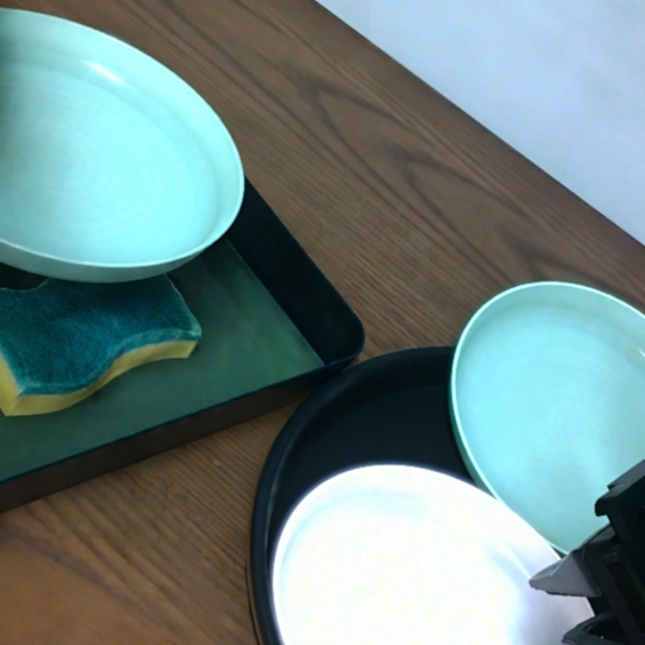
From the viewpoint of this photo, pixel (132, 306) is 0.712 m away.
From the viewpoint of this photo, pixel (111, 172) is 0.670 m away.
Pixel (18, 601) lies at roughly 0.609 m from the camera.
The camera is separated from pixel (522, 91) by 1.010 m.
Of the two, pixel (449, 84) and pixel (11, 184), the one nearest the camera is pixel (11, 184).
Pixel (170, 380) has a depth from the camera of 0.721 m.
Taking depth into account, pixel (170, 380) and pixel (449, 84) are 0.418 m apart.
